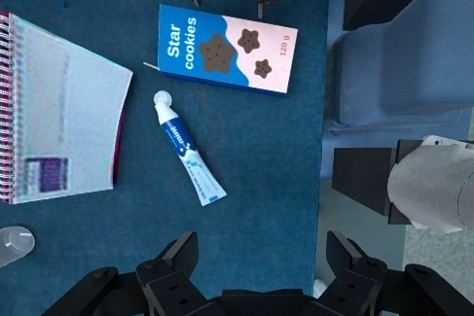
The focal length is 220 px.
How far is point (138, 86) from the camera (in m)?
0.39
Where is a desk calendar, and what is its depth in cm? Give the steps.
Position in the image: (50, 96)
Edges: (65, 39), (65, 196)
Apparent size = 196 - 39 = 157 px
True size: about 21.1 cm
Distance from the camera = focal length * true size / apparent size = 220 * 21.1 / 157 = 29.6 cm
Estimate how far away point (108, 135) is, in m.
0.38
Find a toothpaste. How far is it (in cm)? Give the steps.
Position in the image: (166, 120)
Edges: (158, 92), (214, 200)
Apparent size = sqrt((214 - 158)^2 + (200 - 92)^2) = 122 px
True size: about 21.9 cm
Distance from the camera = focal length * true size / apparent size = 220 * 21.9 / 122 = 39.5 cm
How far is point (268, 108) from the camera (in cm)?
40.6
